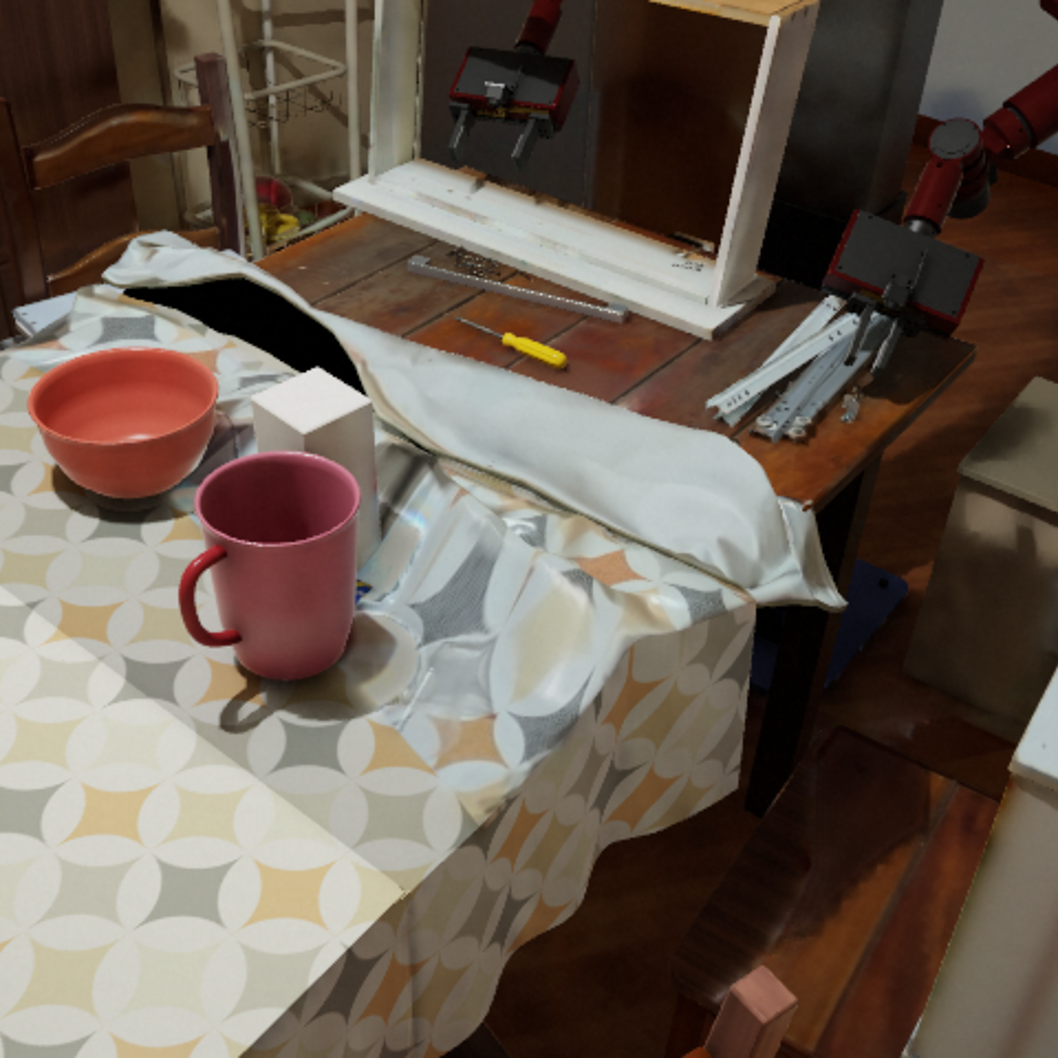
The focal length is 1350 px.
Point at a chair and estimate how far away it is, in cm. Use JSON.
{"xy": [69, 150], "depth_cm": 184.1}
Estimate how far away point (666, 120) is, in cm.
298.6
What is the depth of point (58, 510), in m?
1.250
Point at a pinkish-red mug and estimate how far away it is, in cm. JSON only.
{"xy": [267, 547], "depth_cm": 97.7}
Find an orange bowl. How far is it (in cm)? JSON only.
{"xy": [109, 446], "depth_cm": 119.1}
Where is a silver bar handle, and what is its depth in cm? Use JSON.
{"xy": [589, 309], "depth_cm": 159.5}
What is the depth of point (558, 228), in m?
1.728
